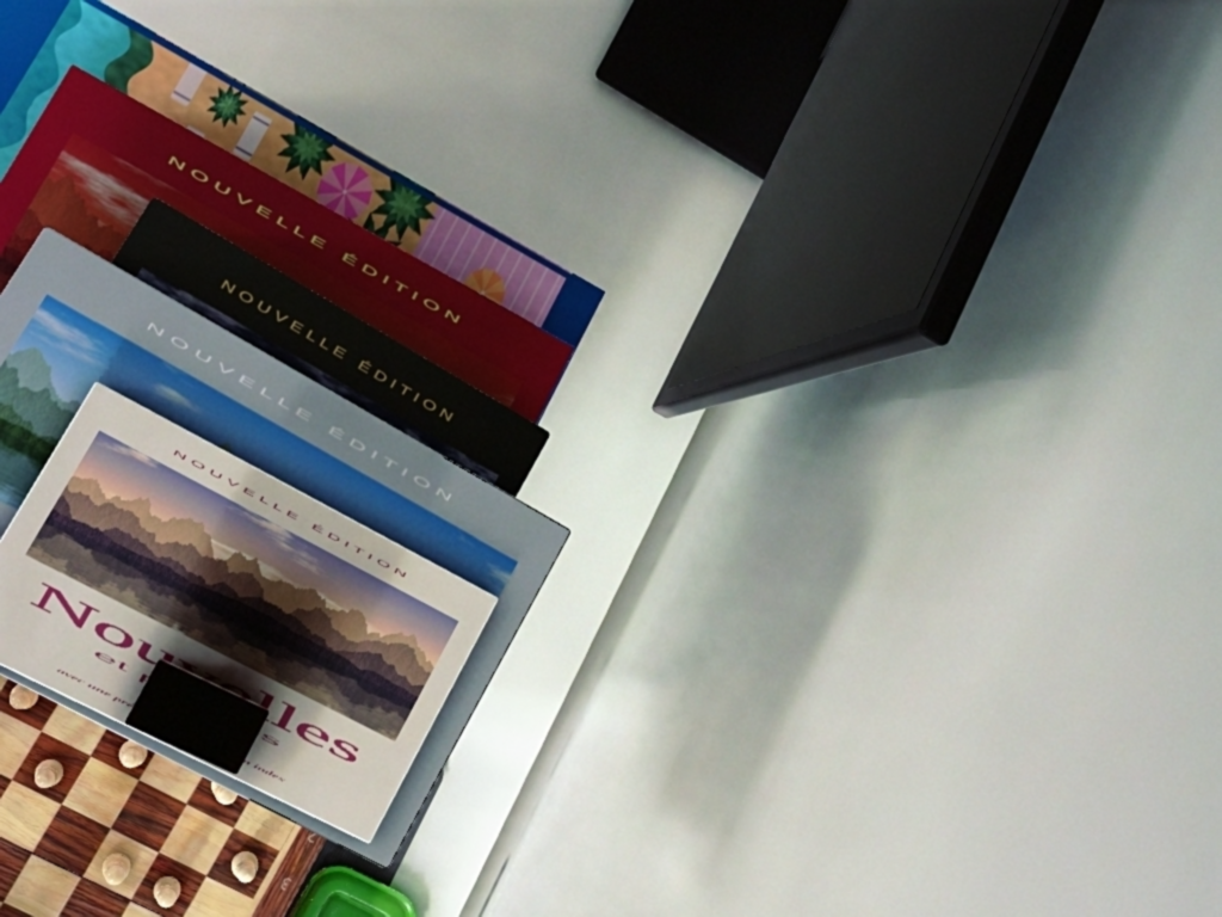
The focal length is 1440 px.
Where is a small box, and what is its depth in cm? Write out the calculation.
Position in the image: (181, 707)
Edge pixels: (142, 690), (252, 742)
Size in the image = √((252 − 142)² + (742 − 690)²) = 122 px
Physical size ≈ 4.5 cm
Depth = focal length × physical size / size in the image = 1440 × 4.5 / 122 = 53.1 cm
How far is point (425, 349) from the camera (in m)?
0.685
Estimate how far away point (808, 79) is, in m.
0.982
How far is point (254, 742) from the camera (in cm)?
55.2
